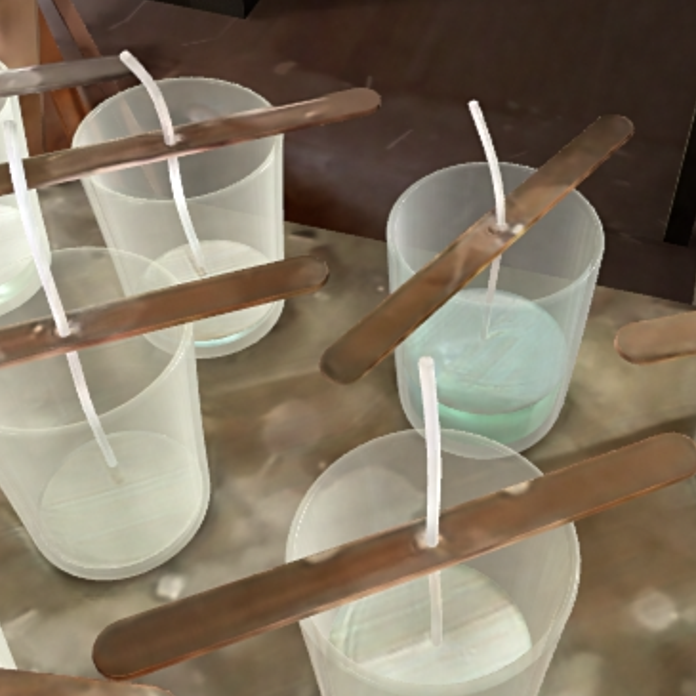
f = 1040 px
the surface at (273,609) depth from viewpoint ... 194 mm
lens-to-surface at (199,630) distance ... 192 mm
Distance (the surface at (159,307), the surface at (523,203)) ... 95 mm
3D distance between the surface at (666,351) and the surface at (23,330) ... 143 mm
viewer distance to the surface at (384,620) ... 245 mm
